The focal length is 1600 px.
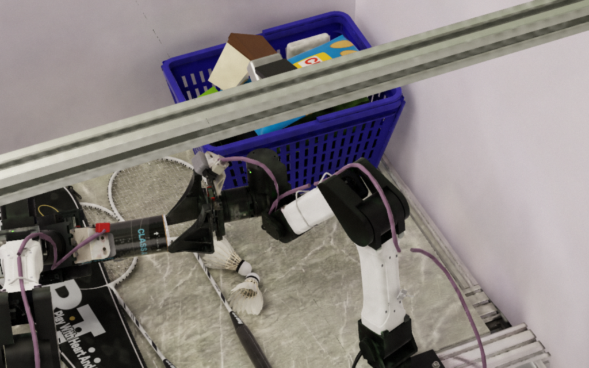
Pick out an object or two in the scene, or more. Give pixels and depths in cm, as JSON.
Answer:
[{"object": "badminton racket", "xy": [244, 331], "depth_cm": 285.4}]

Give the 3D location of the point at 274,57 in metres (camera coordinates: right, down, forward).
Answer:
(-0.024, -0.152, 1.918)

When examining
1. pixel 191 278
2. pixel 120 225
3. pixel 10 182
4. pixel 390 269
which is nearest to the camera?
pixel 10 182

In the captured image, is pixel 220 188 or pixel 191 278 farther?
pixel 191 278

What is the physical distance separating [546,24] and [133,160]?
1.751ft

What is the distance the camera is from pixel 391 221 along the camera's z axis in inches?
98.23

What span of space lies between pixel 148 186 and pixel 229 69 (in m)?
0.320

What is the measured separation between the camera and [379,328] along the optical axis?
2646mm

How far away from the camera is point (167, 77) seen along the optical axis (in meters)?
3.060

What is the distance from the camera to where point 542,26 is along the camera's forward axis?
1.939 meters

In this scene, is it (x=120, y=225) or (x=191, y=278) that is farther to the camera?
(x=191, y=278)

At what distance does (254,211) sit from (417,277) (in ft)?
1.252

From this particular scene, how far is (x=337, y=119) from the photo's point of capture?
9.745 feet

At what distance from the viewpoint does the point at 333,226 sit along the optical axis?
121.30 inches

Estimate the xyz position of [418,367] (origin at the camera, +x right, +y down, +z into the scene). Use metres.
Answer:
(0.217, 0.321, 2.789)

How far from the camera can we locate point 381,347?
266.9 cm

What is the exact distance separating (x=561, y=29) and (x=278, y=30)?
1.252 meters

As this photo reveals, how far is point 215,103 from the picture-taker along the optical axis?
1834mm
